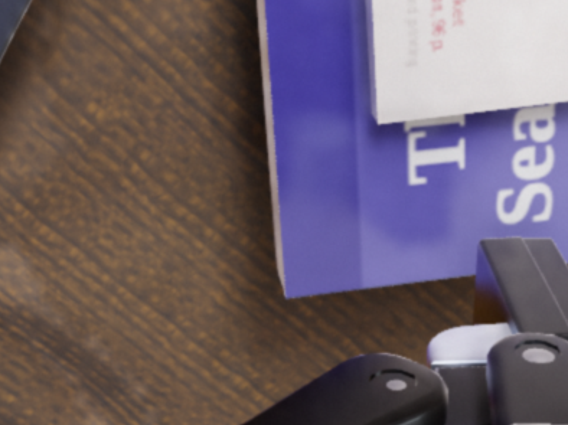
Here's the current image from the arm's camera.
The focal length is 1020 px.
Operator: What depth would a depth sensor at the camera report for the surface at [371, 176] in inches? Round it.
Robot: 7 in from the camera.
Operator: What's the range from the camera to the surface at [26, 261] in inches? Round it.
Robot: The depth is 9 in.
Operator: Which is the more distant of the surface at [81, 424] and the surface at [123, 195]?
Robot: The surface at [81, 424], by depth.
Operator: Is it the case that the surface at [189, 310] lies farther from the camera than the surface at [459, 42]? (Y/N)
Robot: Y
Operator: the depth at the surface at [62, 421] in inches? Round it.
Robot: Estimated at 10 in.
